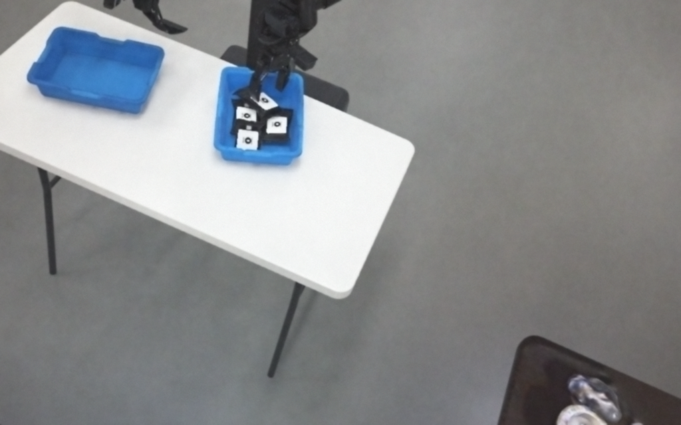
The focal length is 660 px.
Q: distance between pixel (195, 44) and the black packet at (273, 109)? approx. 1.47 m
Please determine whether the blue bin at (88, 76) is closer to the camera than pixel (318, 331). yep
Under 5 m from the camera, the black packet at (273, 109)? yep
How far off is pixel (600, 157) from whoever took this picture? approx. 3.23 m
